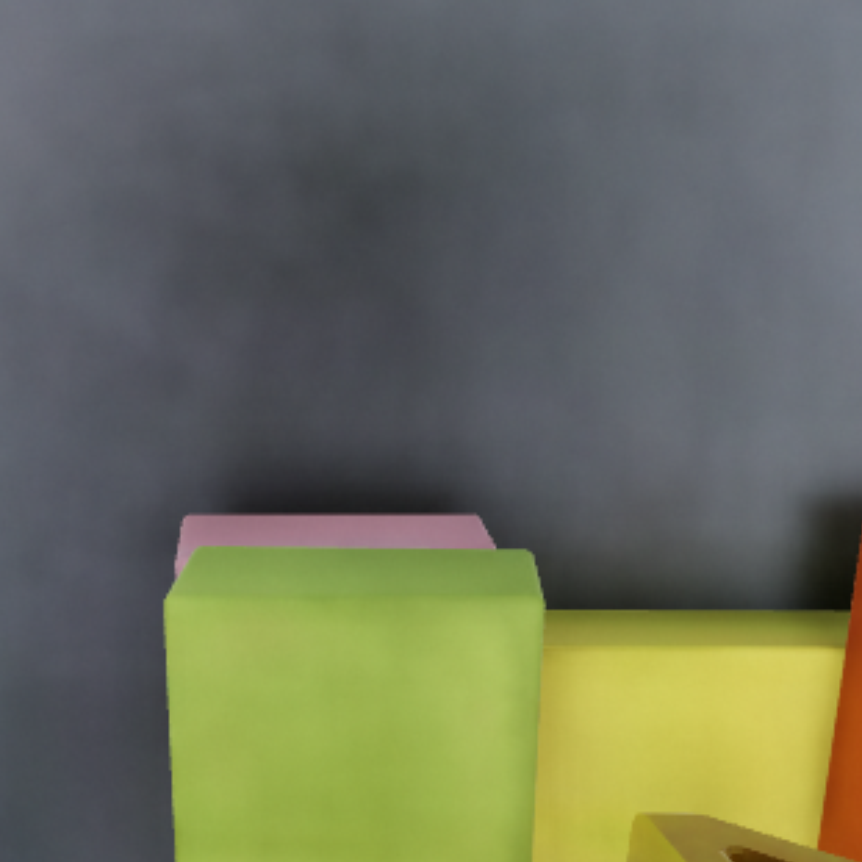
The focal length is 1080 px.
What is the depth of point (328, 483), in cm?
12.4
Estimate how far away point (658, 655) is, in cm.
11.4
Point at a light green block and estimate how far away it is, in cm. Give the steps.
Position in the image: (322, 677)
Endpoints: (174, 825), (534, 825)
Apparent span = 534 - 174 = 360 px
Actual span ~ 3.0 cm
Depth = focal length * actual span / apparent span = 1080 * 3.0 / 360 = 9.0 cm
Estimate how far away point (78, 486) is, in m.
0.126
